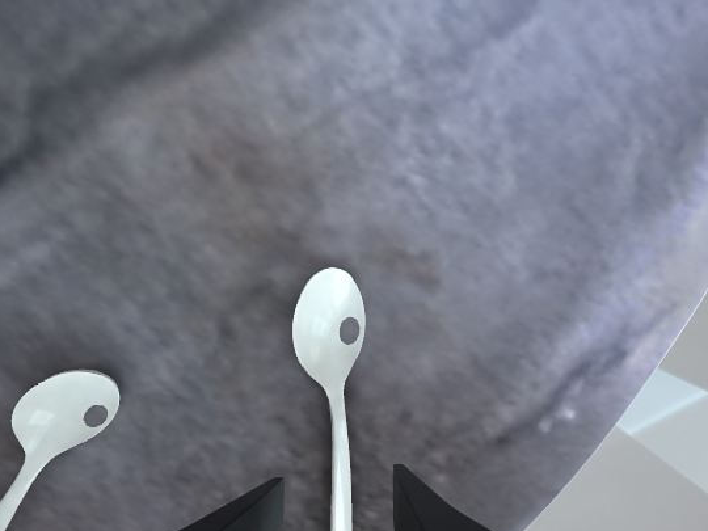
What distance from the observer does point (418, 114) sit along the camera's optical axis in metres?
0.122

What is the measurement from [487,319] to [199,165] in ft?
0.486

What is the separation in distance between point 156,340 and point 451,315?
0.141 meters

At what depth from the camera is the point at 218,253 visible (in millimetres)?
134

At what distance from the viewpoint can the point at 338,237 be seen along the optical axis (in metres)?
0.129

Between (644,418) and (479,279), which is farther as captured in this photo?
(644,418)

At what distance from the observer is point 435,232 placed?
12.6cm

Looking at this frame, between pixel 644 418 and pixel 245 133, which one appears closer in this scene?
pixel 245 133

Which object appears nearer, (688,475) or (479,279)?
(479,279)

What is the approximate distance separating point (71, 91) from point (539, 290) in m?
0.224

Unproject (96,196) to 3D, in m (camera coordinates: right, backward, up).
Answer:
(-0.111, -0.132, 0.030)

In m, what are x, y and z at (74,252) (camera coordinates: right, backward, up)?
(-0.126, -0.137, 0.006)

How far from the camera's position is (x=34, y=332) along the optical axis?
14.3 cm

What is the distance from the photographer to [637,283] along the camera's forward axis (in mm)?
123

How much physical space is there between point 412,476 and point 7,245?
19.1cm

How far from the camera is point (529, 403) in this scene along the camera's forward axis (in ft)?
0.432

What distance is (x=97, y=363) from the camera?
143 mm
